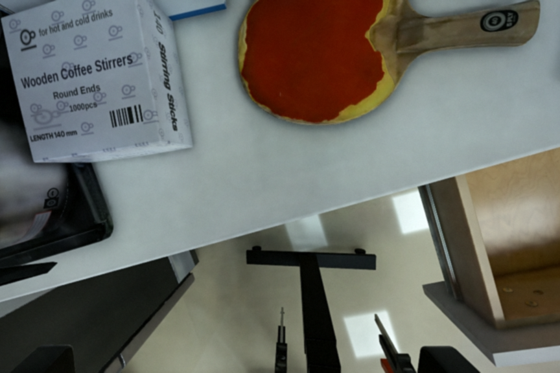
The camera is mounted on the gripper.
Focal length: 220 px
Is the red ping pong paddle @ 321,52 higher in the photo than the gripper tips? Yes.
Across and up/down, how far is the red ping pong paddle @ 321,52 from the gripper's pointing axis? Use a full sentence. To line the gripper up with the red ping pong paddle @ 321,52 in its own frame, it should move 6.9 cm right and 15.7 cm up.
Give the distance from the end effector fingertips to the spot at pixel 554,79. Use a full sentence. The straight-line distance between the gripper tips and the spot at pixel 554,79 is 33.4 cm.
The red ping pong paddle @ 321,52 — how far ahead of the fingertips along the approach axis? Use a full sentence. Ignoring sideways offset, the red ping pong paddle @ 321,52 is ahead of the fingertips along the gripper's axis by 17.3 cm.
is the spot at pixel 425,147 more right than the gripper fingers yes
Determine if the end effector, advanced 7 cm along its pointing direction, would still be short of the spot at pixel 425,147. yes
